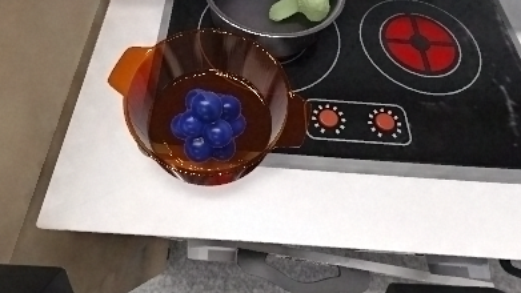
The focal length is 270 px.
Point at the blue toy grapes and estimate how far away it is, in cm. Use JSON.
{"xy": [212, 137], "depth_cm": 14.4}
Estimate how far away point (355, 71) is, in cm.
19.5
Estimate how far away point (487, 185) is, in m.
0.168
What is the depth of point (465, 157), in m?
0.171
